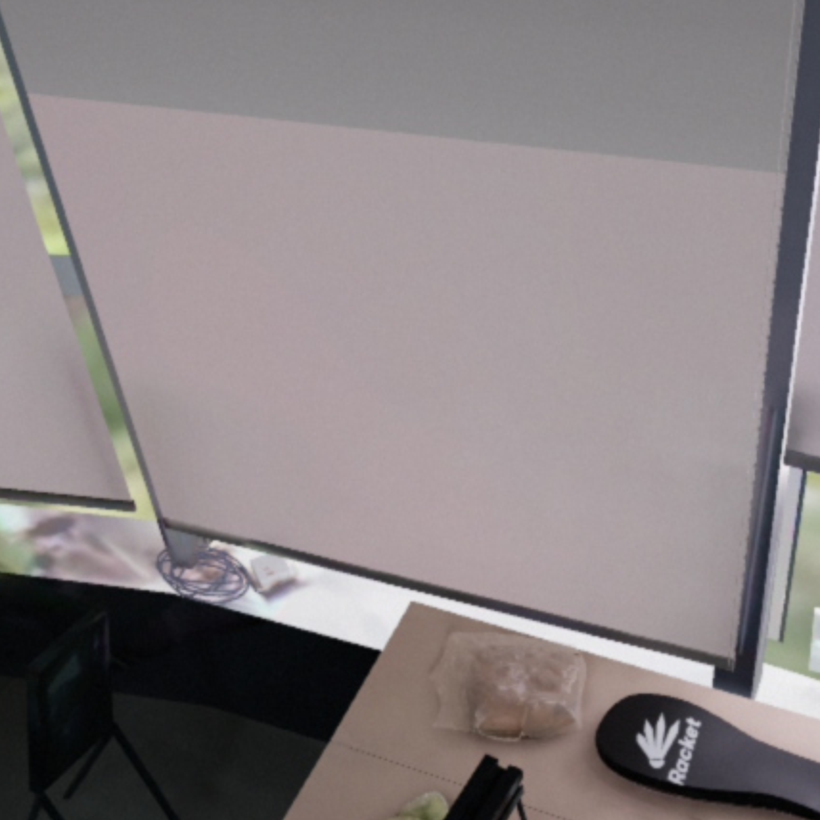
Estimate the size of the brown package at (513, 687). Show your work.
Actual size ≈ 30.6 cm
Endpoints: (431, 681), (581, 693)
Size in the image = √((581 − 431)² + (693 − 681)²) = 150 px
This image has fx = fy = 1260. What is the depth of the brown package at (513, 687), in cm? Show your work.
Depth = focal length × actual size / size in the image = 1260 × 30.6 / 150 = 257.0 cm
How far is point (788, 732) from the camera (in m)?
2.41
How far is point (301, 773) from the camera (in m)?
3.42
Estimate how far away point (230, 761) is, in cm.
347.4
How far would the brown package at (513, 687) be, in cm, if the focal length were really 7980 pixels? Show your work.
Depth = focal length × actual size / size in the image = 7980 × 30.6 / 150 = 1627.9 cm
